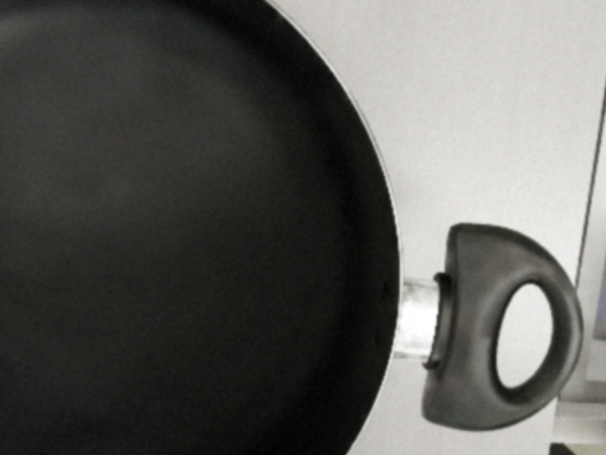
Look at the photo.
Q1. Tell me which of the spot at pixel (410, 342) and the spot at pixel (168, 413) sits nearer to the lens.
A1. spot at pixel (410, 342)

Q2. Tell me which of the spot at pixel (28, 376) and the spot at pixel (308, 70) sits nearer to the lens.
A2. spot at pixel (308, 70)

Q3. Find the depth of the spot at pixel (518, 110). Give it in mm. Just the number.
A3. 366

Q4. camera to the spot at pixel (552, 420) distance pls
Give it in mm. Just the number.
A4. 387

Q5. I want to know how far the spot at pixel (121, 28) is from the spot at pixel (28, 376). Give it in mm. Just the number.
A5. 168

